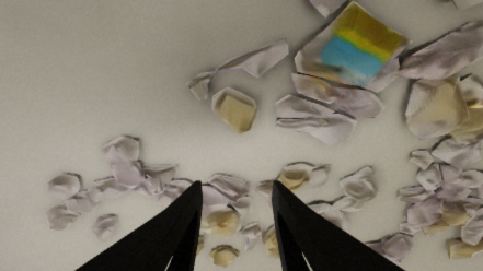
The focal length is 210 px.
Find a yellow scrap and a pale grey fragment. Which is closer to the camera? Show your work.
Yellow scrap: pixel (230, 106), depth ≈ 14.0 cm
Pale grey fragment: pixel (467, 234), depth ≈ 18.6 cm
Compare the depths: 14.0 < 18.6
Closer to the camera: yellow scrap
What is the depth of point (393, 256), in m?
0.194
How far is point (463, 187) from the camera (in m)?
0.166
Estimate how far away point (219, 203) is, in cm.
17.5
